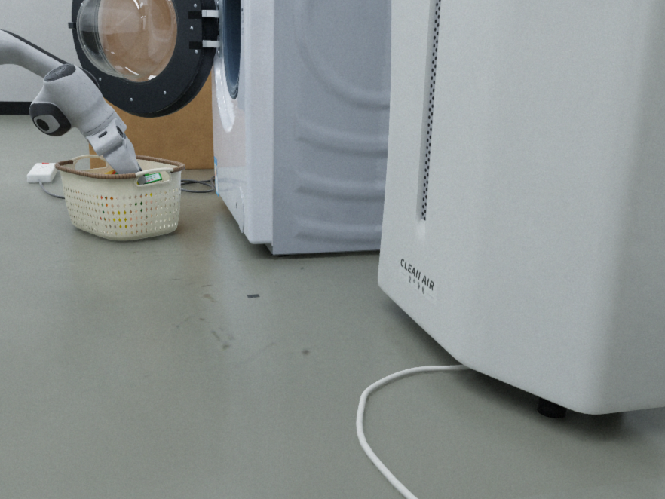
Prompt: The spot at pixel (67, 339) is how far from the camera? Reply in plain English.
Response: It's 1.03 m away.

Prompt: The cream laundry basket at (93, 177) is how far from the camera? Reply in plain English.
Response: It's 1.50 m away.

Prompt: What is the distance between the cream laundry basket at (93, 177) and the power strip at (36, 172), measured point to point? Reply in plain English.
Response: approx 0.82 m

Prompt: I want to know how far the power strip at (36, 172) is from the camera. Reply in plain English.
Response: 2.20 m, roughly.

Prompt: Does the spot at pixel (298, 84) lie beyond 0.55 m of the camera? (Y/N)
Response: Y

